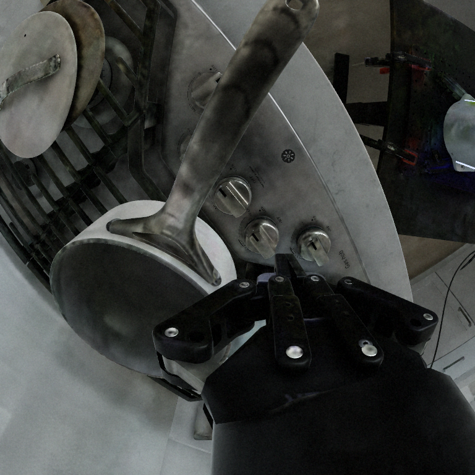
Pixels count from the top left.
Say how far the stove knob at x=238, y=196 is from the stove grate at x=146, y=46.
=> approximately 7.6 inches
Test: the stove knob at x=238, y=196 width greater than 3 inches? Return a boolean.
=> false
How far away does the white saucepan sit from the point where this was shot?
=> approximately 6.7 inches
